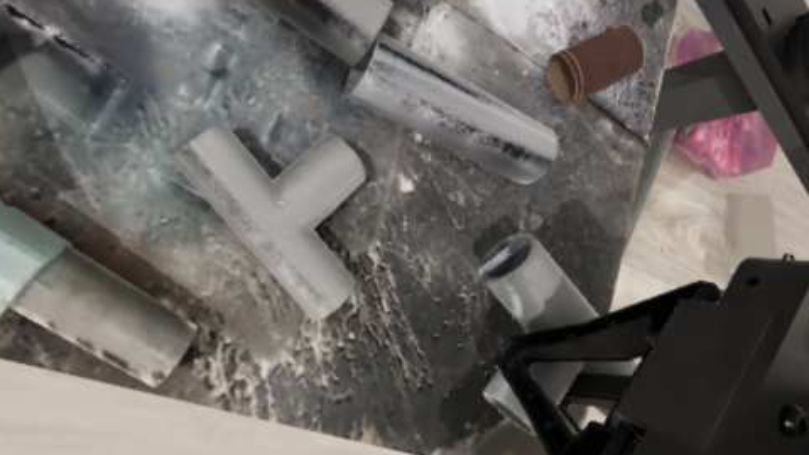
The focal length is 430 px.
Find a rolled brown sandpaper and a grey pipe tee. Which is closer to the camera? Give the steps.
Rolled brown sandpaper: pixel (580, 63), depth ≈ 24.3 cm
Grey pipe tee: pixel (548, 296), depth ≈ 16.4 cm
Depths: 16.4 < 24.3
Closer: grey pipe tee
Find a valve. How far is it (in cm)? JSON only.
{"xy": [61, 296], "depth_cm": 13.8}
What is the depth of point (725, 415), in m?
0.076
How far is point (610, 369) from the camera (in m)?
0.175
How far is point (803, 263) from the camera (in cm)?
8.6
